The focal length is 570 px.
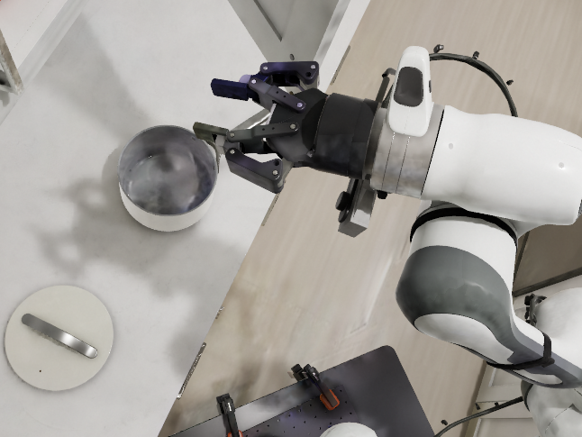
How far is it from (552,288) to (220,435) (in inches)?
53.52

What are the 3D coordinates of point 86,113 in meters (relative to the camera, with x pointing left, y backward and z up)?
(0.456, -1.250, 0.233)

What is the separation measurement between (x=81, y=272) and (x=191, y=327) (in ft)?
0.825

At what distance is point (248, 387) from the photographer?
2.037 m

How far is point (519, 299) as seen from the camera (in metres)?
2.204

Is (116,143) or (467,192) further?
(116,143)

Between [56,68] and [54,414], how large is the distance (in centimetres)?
75.6

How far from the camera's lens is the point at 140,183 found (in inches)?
47.89

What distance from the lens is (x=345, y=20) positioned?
4.868 ft

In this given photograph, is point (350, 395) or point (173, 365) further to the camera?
point (350, 395)

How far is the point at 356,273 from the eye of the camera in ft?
7.467

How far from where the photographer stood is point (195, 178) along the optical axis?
124.7 centimetres

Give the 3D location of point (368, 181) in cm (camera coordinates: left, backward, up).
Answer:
(-7.5, -57.2, 3.6)

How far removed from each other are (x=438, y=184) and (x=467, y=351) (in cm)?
192.1

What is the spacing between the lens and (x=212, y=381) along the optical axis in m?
2.017

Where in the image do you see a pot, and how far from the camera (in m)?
[157, 155], 1.245 m

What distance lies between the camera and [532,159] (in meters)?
0.485

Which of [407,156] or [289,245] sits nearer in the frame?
[407,156]
